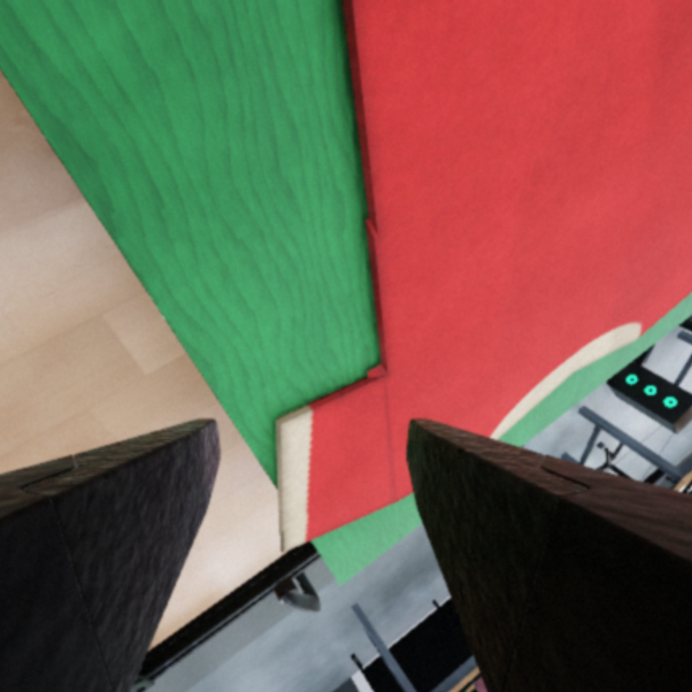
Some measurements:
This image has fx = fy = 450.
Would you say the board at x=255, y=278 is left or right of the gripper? Left, judging by the image.
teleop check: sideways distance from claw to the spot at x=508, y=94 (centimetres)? I'd say 6.0 centimetres to the right.
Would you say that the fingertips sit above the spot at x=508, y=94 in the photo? No.
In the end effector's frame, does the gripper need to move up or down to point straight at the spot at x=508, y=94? For pointing at the spot at x=508, y=94, the required vertical shift in the end effector's frame is up.
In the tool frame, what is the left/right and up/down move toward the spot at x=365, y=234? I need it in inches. It's 0.6 inches to the right and 1.4 inches up in the gripper's frame.
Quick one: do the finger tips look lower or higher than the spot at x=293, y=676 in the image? In the image, the finger tips appear higher than the spot at x=293, y=676.
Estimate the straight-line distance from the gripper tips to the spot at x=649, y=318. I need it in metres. That's about 0.336 metres.
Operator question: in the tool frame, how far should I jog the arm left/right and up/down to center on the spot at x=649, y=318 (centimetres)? To line the gripper up with the spot at x=649, y=318 in its own frame, it should move 24.0 centimetres to the right and 4.2 centimetres down.
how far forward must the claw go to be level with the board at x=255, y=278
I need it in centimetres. Approx. 4.8 centimetres.
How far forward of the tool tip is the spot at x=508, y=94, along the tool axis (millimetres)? Approximately 77 millimetres.
